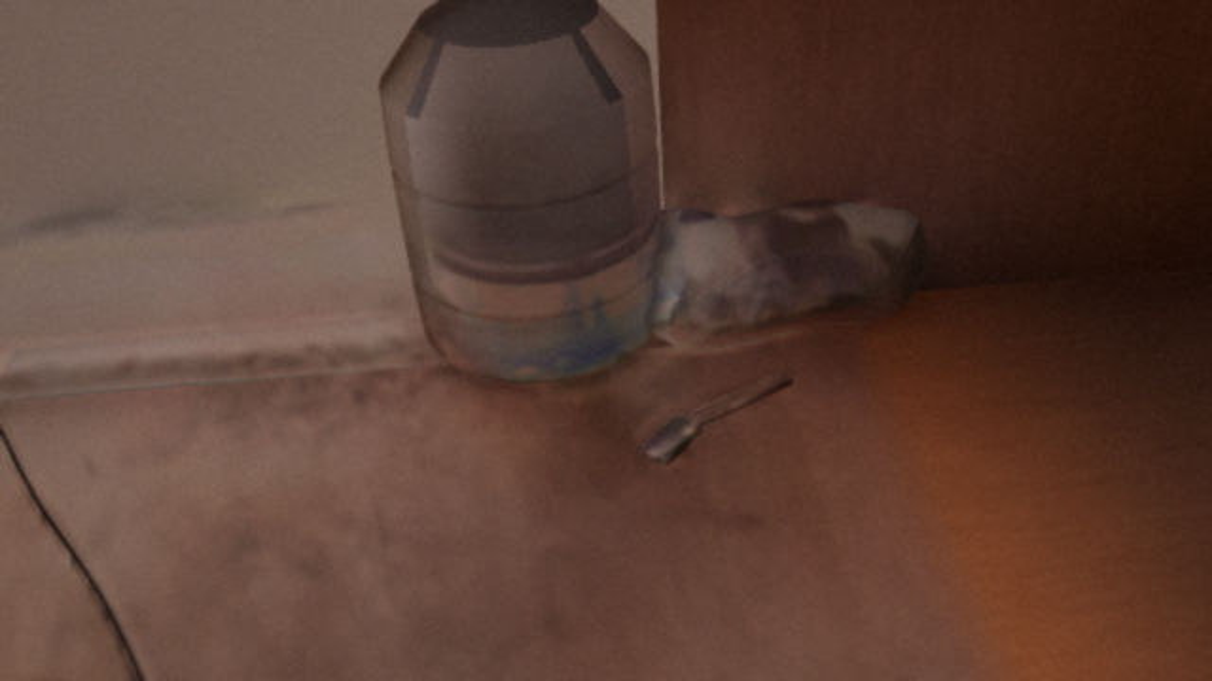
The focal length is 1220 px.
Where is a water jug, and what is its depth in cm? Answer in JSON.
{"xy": [514, 169], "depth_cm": 102.9}
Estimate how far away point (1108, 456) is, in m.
1.030
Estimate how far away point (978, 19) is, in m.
1.095
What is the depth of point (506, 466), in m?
1.070
